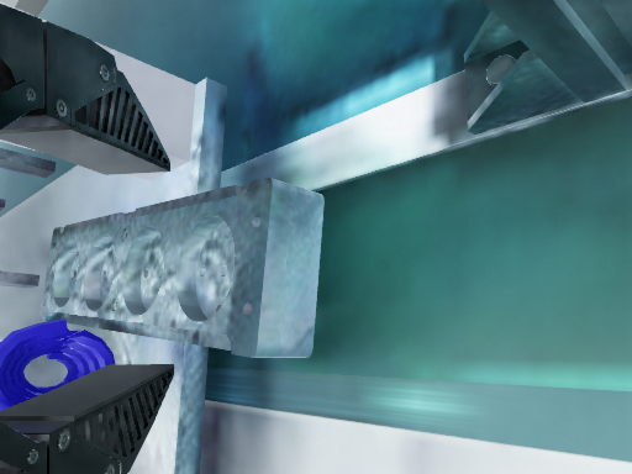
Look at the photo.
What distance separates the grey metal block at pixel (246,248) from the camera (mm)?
About 155 mm.
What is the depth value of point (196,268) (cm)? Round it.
About 19 cm.
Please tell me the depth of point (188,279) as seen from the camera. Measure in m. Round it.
About 0.19 m.
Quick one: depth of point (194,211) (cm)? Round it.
About 18 cm.
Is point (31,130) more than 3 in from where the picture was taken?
Yes.
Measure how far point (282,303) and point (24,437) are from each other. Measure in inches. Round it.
About 3 in.
